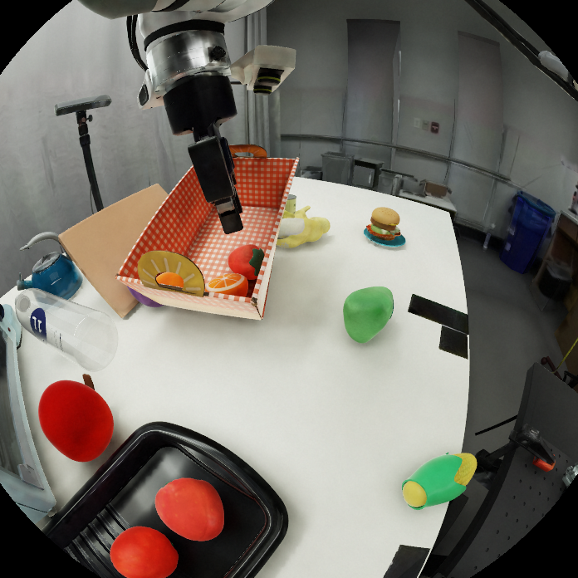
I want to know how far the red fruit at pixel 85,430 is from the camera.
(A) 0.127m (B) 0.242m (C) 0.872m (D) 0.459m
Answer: A
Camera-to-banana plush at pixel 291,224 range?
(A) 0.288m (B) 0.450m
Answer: B
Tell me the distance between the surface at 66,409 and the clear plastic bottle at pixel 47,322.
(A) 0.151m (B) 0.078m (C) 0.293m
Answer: A
